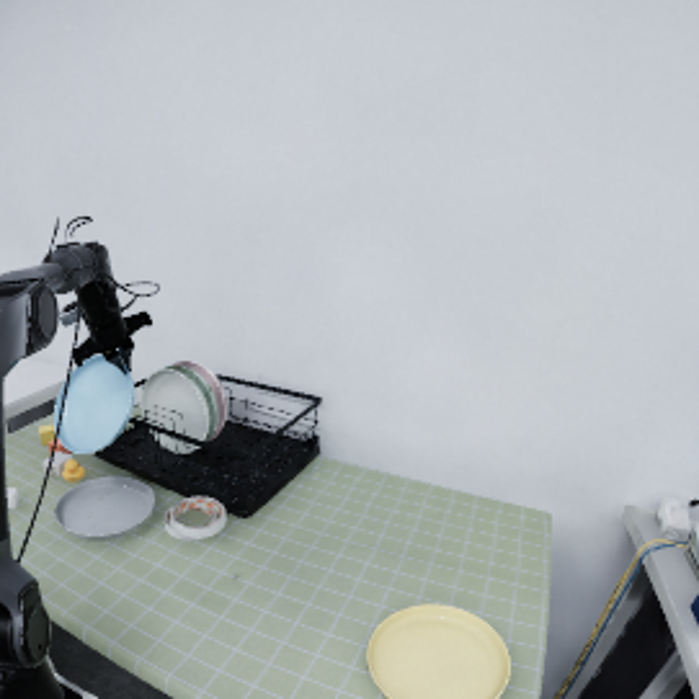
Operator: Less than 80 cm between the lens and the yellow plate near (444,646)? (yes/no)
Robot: Yes
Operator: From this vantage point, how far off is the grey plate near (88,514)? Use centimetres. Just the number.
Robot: 72.3
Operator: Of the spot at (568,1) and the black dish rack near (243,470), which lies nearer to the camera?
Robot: spot at (568,1)
